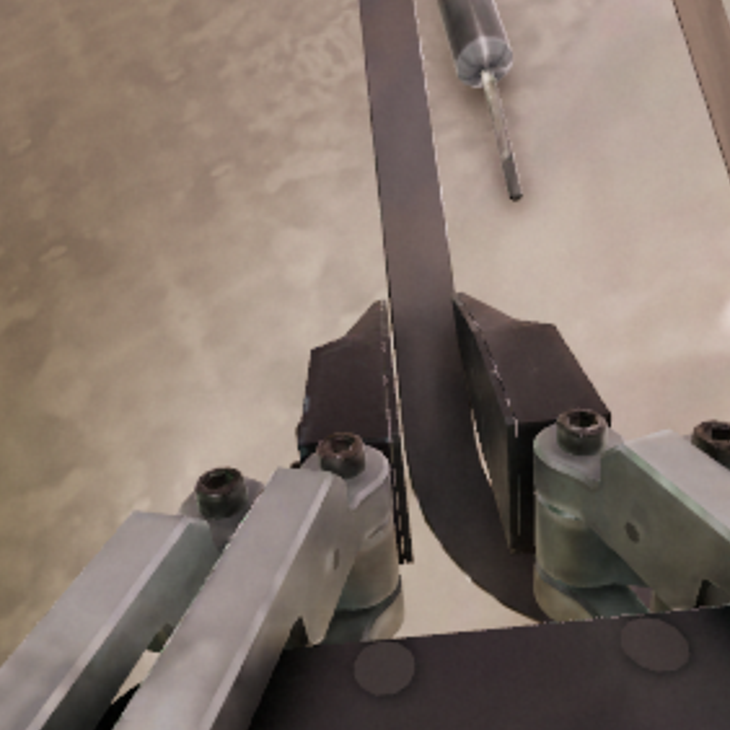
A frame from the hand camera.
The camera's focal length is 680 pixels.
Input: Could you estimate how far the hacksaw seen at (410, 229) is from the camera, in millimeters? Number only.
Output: 140
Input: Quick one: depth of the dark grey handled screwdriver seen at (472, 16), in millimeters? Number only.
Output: 315
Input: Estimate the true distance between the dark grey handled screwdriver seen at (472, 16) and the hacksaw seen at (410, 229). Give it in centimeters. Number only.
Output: 22.7
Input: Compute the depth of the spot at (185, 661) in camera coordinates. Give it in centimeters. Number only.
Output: 4.7
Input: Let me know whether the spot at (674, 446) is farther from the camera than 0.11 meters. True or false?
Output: false
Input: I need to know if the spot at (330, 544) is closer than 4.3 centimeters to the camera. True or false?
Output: false
